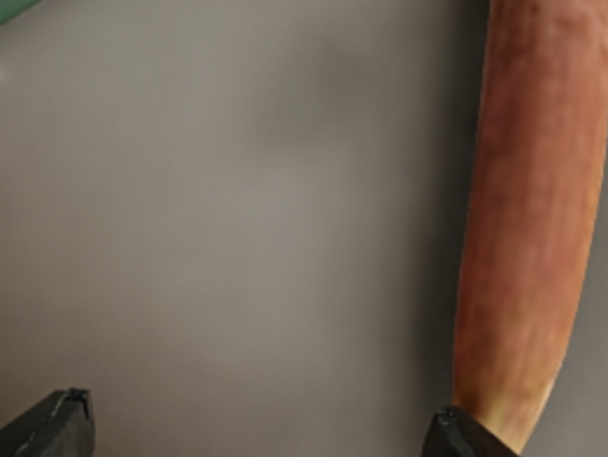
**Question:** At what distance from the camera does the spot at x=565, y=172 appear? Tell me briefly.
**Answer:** That's 11.6 centimetres.

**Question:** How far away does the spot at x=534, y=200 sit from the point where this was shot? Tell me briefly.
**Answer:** 11.5 centimetres.

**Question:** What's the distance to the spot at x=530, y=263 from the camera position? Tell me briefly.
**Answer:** Depth: 11.4 centimetres.

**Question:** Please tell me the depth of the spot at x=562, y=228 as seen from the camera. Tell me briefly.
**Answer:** 11.5 centimetres.

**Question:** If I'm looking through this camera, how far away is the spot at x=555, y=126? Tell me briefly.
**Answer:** The camera is 11.7 centimetres from the spot at x=555, y=126.

